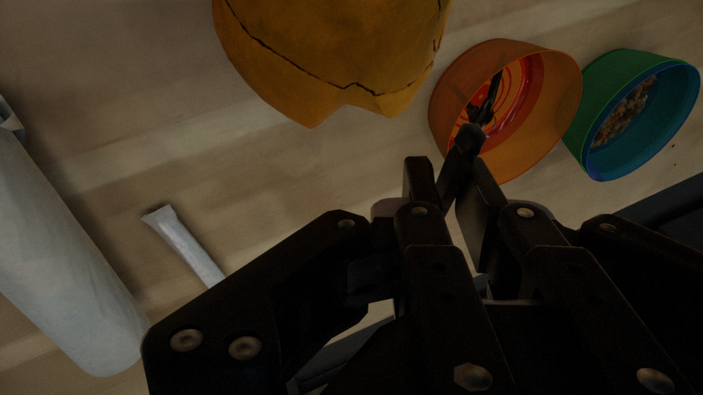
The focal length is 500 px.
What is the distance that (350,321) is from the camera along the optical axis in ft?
0.399

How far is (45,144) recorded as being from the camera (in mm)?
281

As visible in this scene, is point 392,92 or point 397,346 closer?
point 397,346

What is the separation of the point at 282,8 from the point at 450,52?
21.7 centimetres

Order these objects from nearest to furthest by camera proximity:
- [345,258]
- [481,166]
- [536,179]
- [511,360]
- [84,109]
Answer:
[511,360], [345,258], [481,166], [84,109], [536,179]

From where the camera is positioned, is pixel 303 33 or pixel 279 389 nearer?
pixel 279 389

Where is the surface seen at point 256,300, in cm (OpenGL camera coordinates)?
(-1.7, -1.9, -9.1)

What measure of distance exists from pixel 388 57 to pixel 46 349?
0.357m

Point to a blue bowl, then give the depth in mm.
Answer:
[625,148], 489 mm

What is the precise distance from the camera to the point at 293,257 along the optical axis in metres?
0.105

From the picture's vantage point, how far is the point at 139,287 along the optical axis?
381 mm

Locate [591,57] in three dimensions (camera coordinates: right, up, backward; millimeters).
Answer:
(208, 122, -433)

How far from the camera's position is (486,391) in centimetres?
6.9

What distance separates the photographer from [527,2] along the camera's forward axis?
364 mm

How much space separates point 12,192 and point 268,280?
0.684 feet

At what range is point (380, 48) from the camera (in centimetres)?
18.1

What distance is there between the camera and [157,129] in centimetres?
30.4

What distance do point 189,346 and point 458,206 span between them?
109 mm

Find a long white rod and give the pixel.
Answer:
(172, 225)
